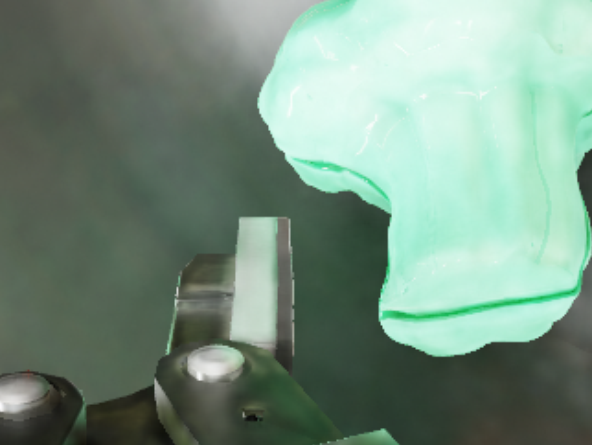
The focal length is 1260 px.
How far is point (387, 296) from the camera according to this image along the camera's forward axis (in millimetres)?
171

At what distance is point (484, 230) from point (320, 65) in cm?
3.4

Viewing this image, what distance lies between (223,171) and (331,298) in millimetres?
29

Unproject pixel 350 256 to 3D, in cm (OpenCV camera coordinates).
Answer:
(1.0, 0.6, 22.4)

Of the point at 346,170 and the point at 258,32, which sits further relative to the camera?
the point at 258,32

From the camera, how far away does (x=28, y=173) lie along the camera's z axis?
0.190 metres

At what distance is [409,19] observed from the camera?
172 millimetres

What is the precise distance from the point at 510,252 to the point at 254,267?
0.038 metres

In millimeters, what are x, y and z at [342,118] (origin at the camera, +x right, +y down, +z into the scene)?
(7, -15, 181)

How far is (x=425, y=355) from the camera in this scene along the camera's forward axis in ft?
0.722

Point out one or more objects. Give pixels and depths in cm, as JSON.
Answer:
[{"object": "green toy broccoli", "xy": [497, 94], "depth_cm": 17.6}]

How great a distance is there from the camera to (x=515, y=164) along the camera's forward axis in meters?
0.173

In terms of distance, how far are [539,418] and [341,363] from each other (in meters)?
0.036

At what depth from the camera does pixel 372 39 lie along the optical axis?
174mm

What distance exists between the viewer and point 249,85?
8.73 inches

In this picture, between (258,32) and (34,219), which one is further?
(258,32)

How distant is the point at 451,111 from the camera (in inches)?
6.92
